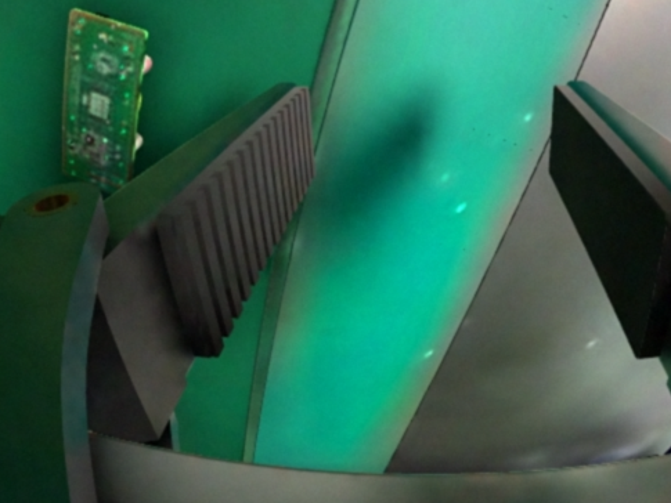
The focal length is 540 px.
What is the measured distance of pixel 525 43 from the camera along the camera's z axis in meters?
0.158

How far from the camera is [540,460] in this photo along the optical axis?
0.352 m

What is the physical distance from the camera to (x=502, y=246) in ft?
0.697

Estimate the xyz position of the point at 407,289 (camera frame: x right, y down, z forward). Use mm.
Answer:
(30, 16, 223)

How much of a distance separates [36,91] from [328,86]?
0.335 ft

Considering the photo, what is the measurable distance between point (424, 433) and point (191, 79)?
22.9cm

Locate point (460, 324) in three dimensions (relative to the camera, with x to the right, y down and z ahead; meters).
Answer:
(0.056, 0.034, 0.242)

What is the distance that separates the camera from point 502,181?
19.3cm

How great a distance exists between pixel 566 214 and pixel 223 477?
0.206 m

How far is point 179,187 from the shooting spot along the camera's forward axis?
0.064m

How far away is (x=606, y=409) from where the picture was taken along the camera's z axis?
32.1 centimetres

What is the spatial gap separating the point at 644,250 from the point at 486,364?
220 millimetres

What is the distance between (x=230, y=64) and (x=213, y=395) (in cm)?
17.0

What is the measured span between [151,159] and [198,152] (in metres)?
0.118

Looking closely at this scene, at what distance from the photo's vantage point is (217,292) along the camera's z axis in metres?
0.069

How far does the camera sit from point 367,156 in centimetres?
18.1

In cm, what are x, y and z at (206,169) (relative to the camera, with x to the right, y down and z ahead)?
(-1.7, -1.0, 7.0)

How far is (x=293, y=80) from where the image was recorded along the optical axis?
167 millimetres
